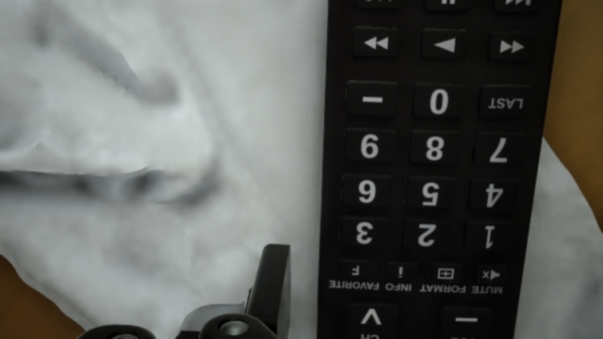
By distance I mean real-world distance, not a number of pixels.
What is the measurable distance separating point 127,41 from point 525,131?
9.4cm

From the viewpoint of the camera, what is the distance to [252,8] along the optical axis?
15.5 cm

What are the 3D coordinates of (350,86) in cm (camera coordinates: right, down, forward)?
(1.1, -1.8, 13.8)

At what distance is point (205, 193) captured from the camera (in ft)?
0.544

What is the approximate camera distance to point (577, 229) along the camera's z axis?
16.5cm

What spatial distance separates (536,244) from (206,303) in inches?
3.48

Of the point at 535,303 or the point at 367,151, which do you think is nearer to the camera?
the point at 367,151

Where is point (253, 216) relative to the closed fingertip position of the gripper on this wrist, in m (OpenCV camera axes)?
(-0.049, -0.014, 0.002)

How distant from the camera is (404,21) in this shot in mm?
134

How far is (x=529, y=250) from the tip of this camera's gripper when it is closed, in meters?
0.025

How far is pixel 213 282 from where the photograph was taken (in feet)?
0.552

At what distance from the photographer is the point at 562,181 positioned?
161 mm

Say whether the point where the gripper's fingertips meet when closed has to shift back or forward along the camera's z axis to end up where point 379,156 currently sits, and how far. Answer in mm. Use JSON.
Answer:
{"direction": "back", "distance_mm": 23}

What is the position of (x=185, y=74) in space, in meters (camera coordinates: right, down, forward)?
(-0.029, -0.023, 0.157)

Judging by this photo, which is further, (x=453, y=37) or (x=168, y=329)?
(x=168, y=329)

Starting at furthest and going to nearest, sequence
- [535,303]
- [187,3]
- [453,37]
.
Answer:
[535,303]
[187,3]
[453,37]

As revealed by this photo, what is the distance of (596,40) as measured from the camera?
15.6cm

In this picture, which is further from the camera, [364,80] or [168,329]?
[168,329]

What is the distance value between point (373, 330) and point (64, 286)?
0.250 feet

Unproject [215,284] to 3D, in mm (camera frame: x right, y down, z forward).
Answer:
(-23, 31, 168)

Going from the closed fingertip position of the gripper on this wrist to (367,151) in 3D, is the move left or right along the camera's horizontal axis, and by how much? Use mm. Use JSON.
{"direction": "left", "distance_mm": 22}

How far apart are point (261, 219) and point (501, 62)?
0.072 m

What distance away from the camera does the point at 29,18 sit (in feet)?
0.500

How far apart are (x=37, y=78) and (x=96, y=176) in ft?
0.089

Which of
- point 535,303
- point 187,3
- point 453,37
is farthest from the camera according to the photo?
point 535,303

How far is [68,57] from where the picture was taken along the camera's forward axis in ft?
0.509

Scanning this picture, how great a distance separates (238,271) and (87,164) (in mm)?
48
